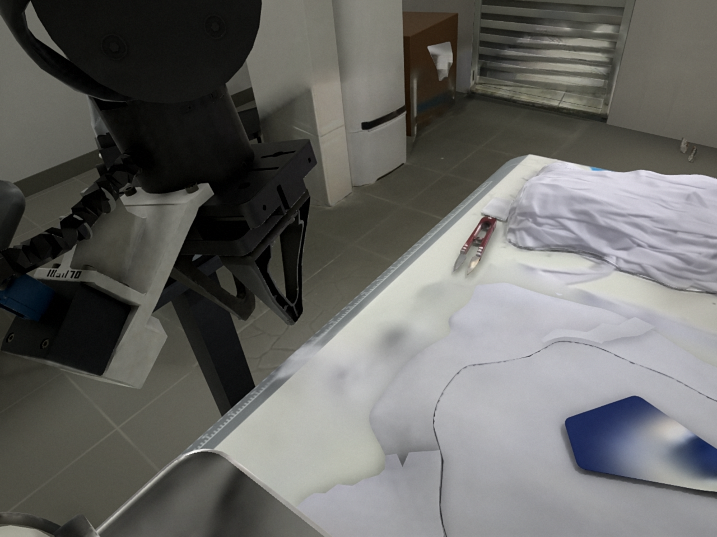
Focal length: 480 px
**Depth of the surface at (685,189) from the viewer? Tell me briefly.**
About 50.8cm.

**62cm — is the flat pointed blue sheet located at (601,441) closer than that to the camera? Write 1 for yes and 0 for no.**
1

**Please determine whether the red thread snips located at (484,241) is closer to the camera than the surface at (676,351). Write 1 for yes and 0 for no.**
0

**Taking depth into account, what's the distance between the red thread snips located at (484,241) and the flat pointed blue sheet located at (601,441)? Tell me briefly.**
Close to 25.6cm.

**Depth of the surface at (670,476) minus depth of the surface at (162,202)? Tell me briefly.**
7.5cm farther.

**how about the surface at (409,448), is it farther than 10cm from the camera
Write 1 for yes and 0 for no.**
1

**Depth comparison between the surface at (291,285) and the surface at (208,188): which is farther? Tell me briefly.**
Farther: the surface at (291,285)

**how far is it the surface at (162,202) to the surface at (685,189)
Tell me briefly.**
52.6cm

